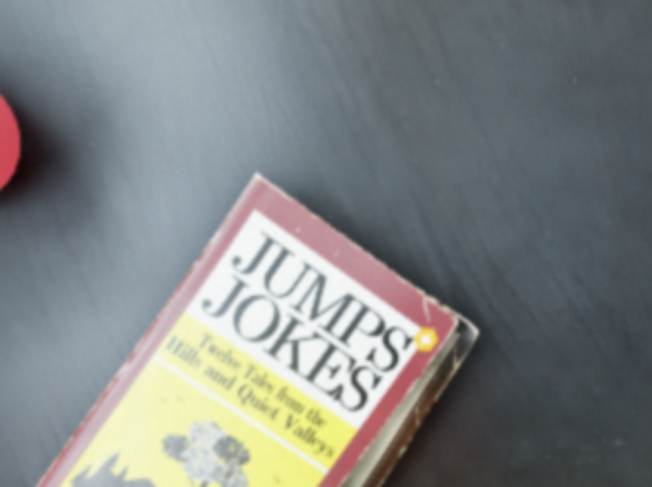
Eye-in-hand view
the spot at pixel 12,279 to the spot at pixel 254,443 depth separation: 1.6 inches
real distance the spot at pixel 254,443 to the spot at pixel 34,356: 4.4 inches
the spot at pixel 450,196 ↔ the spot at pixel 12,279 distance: 7.8 inches
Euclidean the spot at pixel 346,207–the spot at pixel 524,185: 3.3 inches
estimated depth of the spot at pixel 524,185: 9.8 inches
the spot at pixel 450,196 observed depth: 10.0 inches
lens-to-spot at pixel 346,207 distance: 10.1 inches
